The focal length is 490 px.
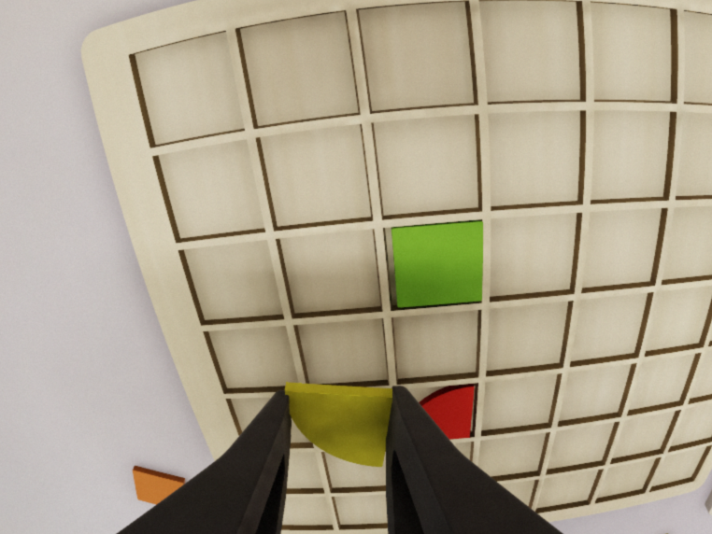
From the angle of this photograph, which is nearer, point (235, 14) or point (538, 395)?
point (235, 14)

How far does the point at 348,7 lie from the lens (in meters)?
0.104

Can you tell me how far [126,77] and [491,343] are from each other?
13.0 centimetres

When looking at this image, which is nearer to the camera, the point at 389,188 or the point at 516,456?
the point at 389,188

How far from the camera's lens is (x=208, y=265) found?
0.455ft

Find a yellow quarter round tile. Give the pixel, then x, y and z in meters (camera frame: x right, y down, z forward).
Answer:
(350, 421), at (-0.001, 0.035, 0.109)

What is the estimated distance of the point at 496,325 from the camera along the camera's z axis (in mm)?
146

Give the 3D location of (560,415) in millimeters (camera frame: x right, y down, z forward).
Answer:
(75, 53, 164)

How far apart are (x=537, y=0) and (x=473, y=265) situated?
2.85 inches

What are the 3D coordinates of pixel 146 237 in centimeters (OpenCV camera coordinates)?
(-6.0, -0.9, 13.2)

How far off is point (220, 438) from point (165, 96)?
0.120m

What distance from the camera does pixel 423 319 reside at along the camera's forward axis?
14.6 centimetres

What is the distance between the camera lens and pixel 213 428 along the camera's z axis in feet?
0.545

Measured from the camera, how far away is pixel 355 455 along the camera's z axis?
0.376 feet

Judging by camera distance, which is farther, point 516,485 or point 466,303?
point 516,485

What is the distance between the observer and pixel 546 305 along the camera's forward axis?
0.142 m

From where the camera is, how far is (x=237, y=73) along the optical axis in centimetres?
11.1

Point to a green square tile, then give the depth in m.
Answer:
(454, 254), 0.132 m

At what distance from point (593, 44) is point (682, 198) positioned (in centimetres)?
5.3
